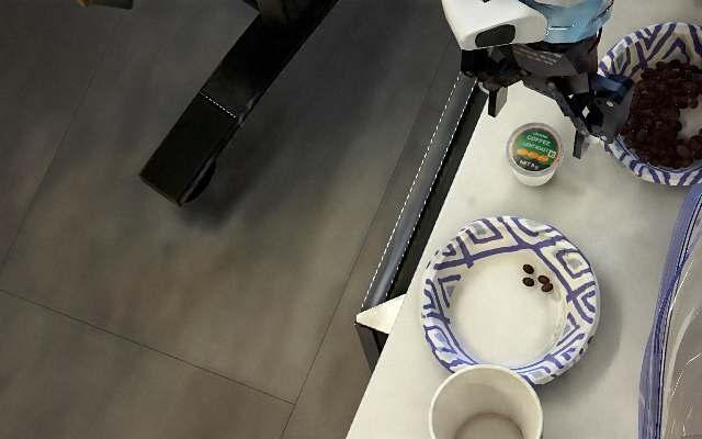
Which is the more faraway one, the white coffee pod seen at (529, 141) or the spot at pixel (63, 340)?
In this photo, of the white coffee pod seen at (529, 141) and the spot at pixel (63, 340), the more distant one is the spot at pixel (63, 340).
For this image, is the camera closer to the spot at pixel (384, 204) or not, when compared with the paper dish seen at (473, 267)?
No.
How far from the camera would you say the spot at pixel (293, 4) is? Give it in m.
Along the camera's viewing axis, the spot at pixel (293, 4) is 2.44 m out.
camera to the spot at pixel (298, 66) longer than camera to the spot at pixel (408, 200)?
Yes.
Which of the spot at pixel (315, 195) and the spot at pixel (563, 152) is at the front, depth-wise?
Between the spot at pixel (315, 195) and the spot at pixel (563, 152), the lens is nearest to the spot at pixel (563, 152).
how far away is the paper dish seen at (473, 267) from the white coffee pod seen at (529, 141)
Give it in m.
Going straight from the white coffee pod seen at (529, 141) to the paper dish seen at (473, 267) covers 0.12 m.
